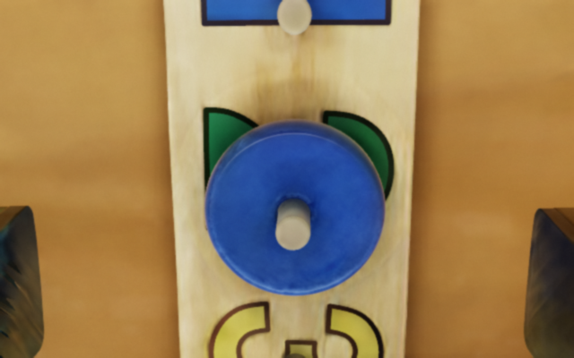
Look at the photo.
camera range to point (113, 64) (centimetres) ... 15
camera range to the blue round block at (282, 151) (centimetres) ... 14
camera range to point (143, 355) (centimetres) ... 17
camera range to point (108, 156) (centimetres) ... 16
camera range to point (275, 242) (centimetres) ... 14
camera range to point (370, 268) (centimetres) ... 15
